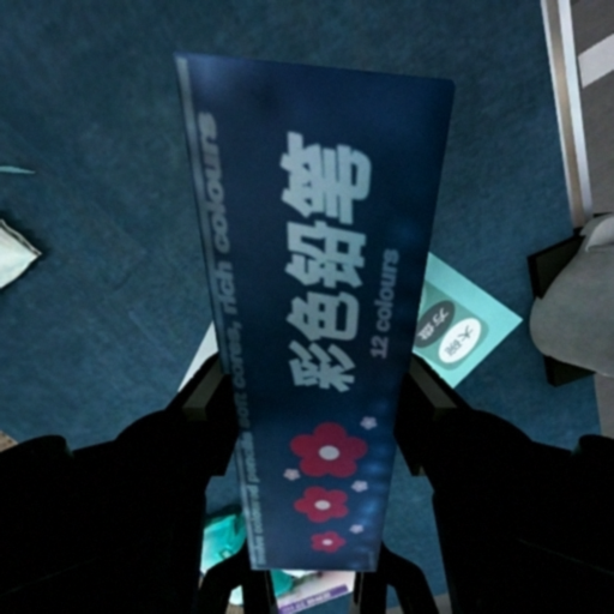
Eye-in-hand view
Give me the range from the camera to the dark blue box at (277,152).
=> 1.6 inches
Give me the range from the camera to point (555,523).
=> 1.1 inches
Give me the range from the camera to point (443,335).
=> 5.2 inches
